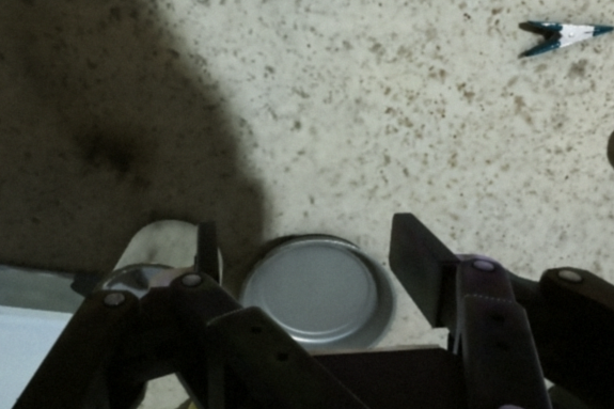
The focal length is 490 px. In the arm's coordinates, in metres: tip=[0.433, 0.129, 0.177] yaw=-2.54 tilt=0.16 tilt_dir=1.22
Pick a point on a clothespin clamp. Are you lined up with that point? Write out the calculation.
Clothespin clamp: pixel (570, 31)
Going straight down, the gripper lands at: (286, 89)
Gap right in the picture: about 0.191 m
Gap up in the picture: about 0.046 m
Picture right, in the arm's axes = (cos(yaw), sin(yaw)) = (cos(-2.54), sin(-2.54)) = (-0.824, -0.566)
Picture up, in the arm's axes = (-sin(yaw), cos(yaw)) = (0.566, -0.824)
Move = gap right * picture right + gap up * picture up = 0.191 * (-0.824, -0.566) + 0.046 * (0.566, -0.824) = (-0.131, -0.146) m
Target = tip + move = (0.433, 0.129) + (-0.131, -0.146) = (0.302, -0.017) m
Distance to move = sqrt((-0.131)^2 + (-0.146)^2) = 0.196 m
Lined up (within 0.02 m)? 0.196 >= 0.02, so no
